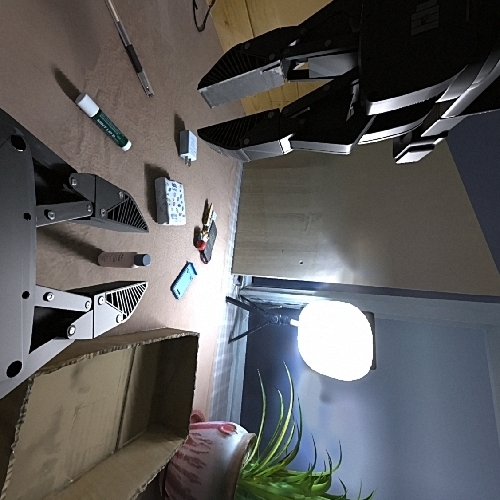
Which one is closer to the fingertips here, the small pink bottle near column 108, row 258 or the potted plant near column 240, row 489? Use a full sentence.
The jaws are nearer to one of the small pink bottle near column 108, row 258 and the potted plant near column 240, row 489, namely the small pink bottle.
how much to move the arm left or right and up or down so it lines up with the gel pen near column 108, row 1
Use a full sentence.
You point straight at the gel pen near column 108, row 1 after moving 82 mm left and 344 mm up.
How much must you move, and which ways, to put your fingers on the spot at column 22, row 478? Use a full sentence.
The TCP reaches the spot at column 22, row 478 after a tool-frame translation of 121 mm left, 212 mm down and 10 mm forward.
what's the side-to-side gap from the fingers to the green lip balm stick near column 94, row 115
Use a full sentence.
The arm's lateral step to align the jaws with the green lip balm stick near column 94, row 115 is 85 mm left.
